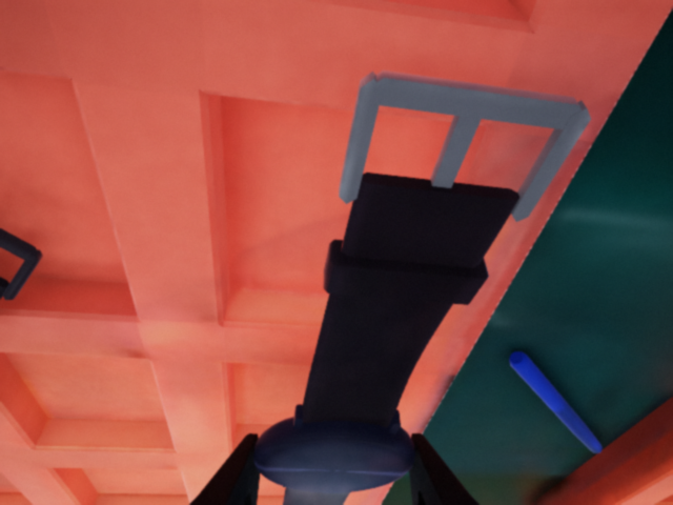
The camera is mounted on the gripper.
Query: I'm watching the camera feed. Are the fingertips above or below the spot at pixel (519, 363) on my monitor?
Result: below
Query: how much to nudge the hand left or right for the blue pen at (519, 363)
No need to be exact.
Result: right 3 inches
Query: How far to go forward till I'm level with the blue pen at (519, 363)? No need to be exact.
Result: 2 inches
